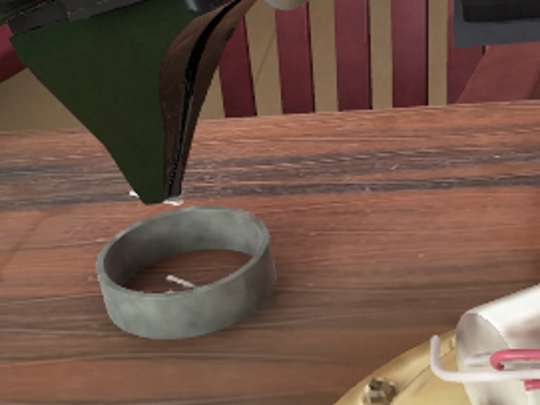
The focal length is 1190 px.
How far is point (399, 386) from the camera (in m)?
0.344
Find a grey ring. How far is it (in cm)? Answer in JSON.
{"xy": [184, 236], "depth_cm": 51.4}
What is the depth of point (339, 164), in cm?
57.4
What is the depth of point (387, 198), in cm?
54.0
